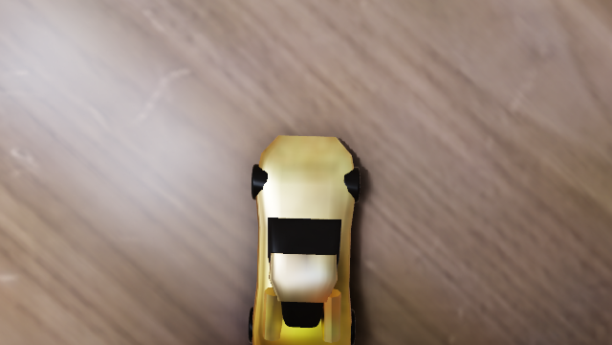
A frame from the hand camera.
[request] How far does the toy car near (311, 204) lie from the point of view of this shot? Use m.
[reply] Close to 0.161 m.
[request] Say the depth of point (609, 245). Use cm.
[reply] Estimated at 17.1 cm.
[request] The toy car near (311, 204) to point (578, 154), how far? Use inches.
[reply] Best guess: 3.0 in.
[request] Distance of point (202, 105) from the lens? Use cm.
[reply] 17.0 cm.
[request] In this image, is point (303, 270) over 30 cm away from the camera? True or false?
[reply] false
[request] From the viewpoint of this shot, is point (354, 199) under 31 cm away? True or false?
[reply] true
